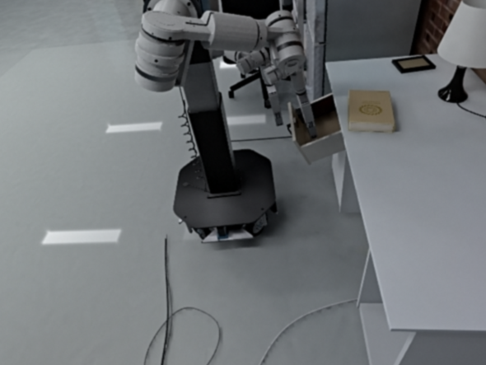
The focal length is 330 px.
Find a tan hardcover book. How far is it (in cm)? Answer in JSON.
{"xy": [364, 116], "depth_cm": 122.7}
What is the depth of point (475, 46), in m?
1.095
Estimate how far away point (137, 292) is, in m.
1.629
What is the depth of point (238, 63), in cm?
137.9
